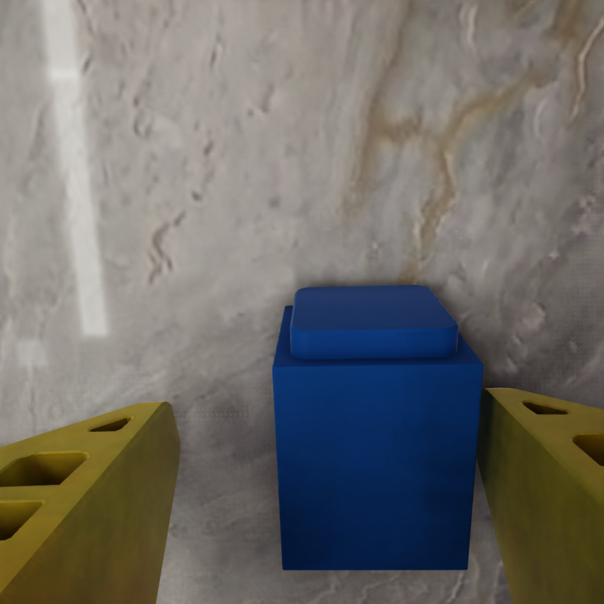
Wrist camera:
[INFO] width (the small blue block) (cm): 3
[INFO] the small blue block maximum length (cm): 5
